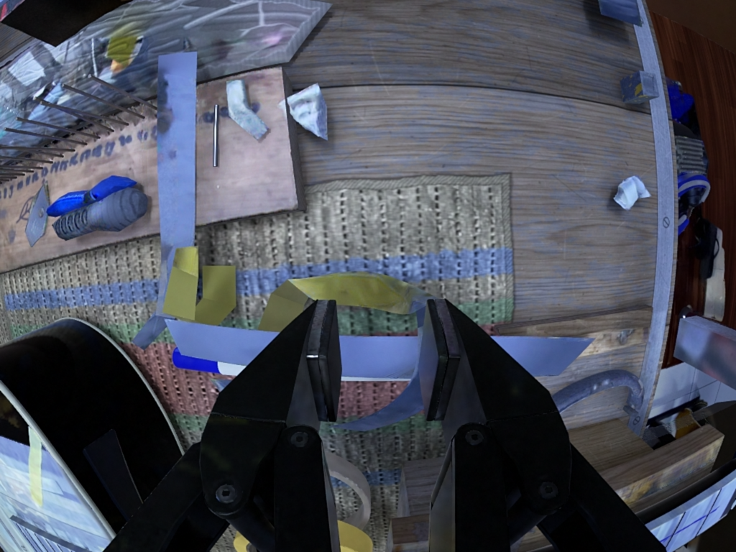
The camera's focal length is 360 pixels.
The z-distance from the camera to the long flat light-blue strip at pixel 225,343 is 5.9 inches.
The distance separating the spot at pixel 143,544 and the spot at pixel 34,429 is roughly 5.0 inches.
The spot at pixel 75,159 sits 5.9 inches from the camera.
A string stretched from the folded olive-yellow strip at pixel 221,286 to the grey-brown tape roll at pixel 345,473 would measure 5.1 inches.
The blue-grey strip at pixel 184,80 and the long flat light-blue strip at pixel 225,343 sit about 5.1 inches from each other.
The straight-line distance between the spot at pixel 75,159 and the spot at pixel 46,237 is 2.1 inches.
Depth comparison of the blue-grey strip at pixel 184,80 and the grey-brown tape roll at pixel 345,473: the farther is the grey-brown tape roll.
